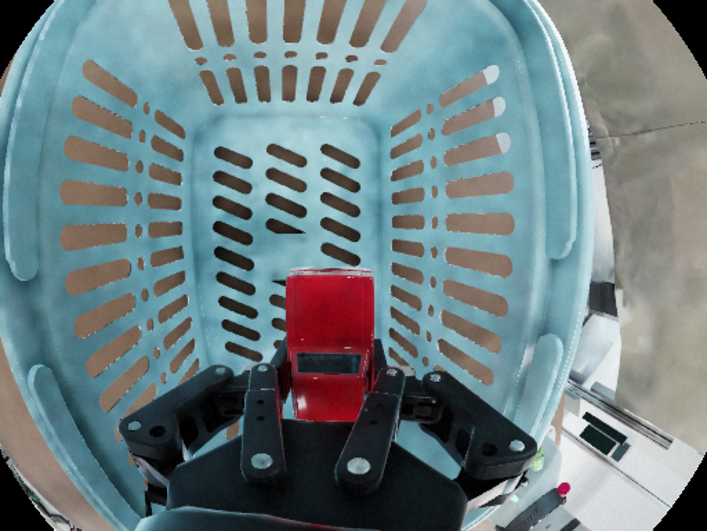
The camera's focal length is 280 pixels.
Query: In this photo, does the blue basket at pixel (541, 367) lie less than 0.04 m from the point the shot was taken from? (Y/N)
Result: N
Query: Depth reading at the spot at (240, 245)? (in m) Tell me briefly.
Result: Roughly 0.221 m.
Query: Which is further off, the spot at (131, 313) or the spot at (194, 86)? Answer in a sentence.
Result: That's the spot at (194, 86).
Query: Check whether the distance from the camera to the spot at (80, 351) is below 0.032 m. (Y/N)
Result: N
